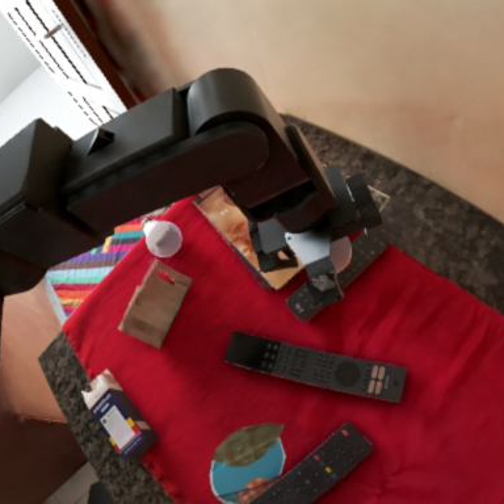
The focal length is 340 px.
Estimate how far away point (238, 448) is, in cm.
37.7
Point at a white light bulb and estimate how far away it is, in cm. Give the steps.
Location: (164, 243)
Edge pixels: (158, 221), (169, 255)
Size in pixels = √((169 − 158)² + (255 − 221)²) = 36 px
Real size ≈ 5.7 cm
Depth = focal length × real size / size in pixels = 340 × 5.7 / 36 = 53.8 cm
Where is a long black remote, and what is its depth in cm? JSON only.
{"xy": [334, 457], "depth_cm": 32.8}
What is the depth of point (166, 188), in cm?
22.4
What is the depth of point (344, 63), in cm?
41.4
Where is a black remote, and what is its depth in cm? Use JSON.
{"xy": [313, 369], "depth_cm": 38.5}
